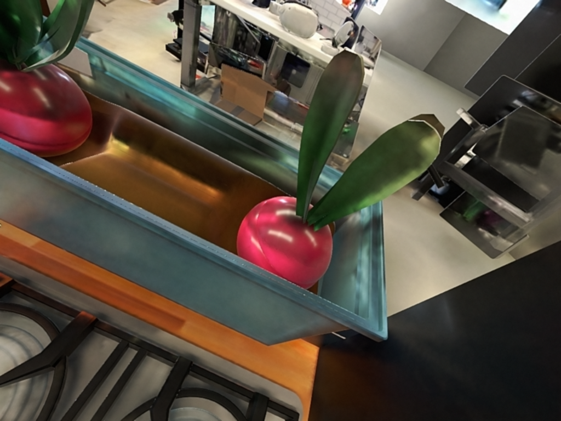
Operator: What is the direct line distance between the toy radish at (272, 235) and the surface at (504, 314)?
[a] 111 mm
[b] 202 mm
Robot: [a] 111 mm
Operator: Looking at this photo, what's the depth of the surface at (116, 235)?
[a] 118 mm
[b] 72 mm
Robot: [a] 118 mm
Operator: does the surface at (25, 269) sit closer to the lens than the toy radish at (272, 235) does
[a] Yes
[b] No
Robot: [b] No
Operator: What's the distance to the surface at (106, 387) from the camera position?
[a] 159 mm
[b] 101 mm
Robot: [a] 159 mm
